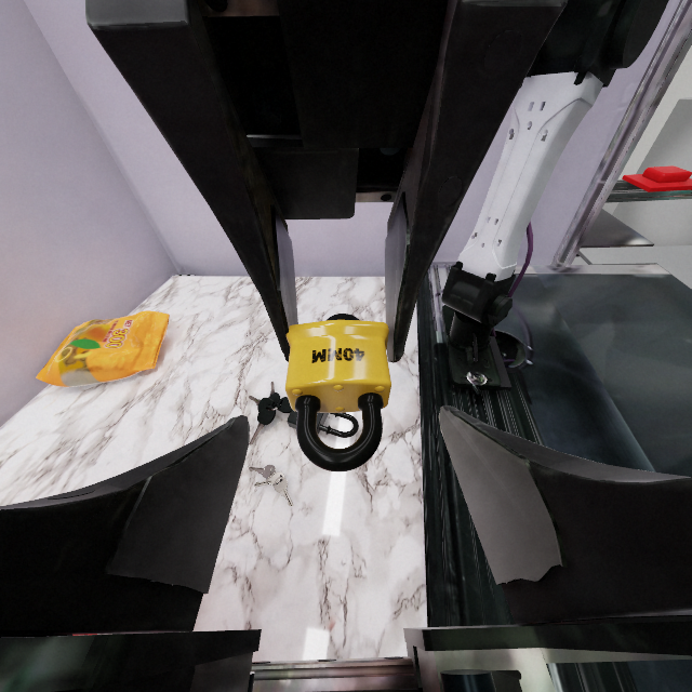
point x=466, y=221 distance to camera = 62.9 centimeters
Euclidean the black headed keys at x=270, y=402–the silver keys at x=280, y=487 = 12.5 centimeters
point x=158, y=359 depth value = 54.9 centimeters
lens-to-black headed keys at x=270, y=402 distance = 42.5 centimeters
3D distance between the orange snack bag at x=105, y=359 and the yellow padlock at x=323, y=359 = 56.5 centimeters
point x=550, y=422–point x=545, y=562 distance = 39.4 centimeters
viewer distance to the orange snack bag at x=105, y=359 = 48.5 centimeters
